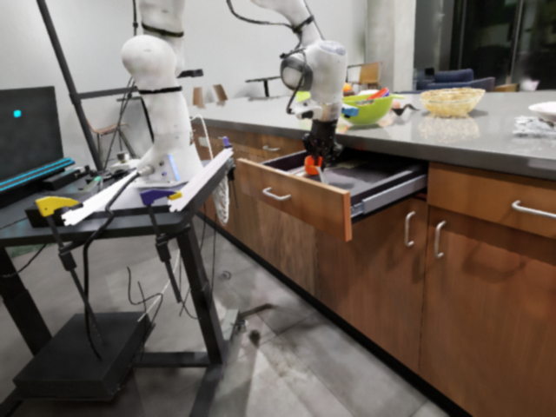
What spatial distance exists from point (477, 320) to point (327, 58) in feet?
2.545

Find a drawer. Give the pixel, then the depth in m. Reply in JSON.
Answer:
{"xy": [480, 201], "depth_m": 0.743}

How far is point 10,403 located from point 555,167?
1.815m

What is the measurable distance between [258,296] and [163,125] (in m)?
1.162

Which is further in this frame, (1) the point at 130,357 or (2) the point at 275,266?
(2) the point at 275,266

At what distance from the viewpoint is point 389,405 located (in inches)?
45.11

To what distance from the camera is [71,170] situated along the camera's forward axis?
4.189ft

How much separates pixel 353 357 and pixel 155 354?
2.707ft

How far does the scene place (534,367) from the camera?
2.539 feet

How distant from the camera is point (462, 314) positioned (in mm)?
897

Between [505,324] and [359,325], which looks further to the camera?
[359,325]

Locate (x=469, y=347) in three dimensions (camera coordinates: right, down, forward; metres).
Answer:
(0.536, 0.390, 0.912)

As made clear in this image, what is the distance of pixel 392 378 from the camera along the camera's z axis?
124.0 centimetres

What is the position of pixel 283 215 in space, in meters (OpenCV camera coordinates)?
(0.027, 0.036, 1.579)

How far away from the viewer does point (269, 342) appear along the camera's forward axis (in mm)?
1478

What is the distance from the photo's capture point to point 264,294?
1808 mm

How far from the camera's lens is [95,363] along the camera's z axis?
1.215 m
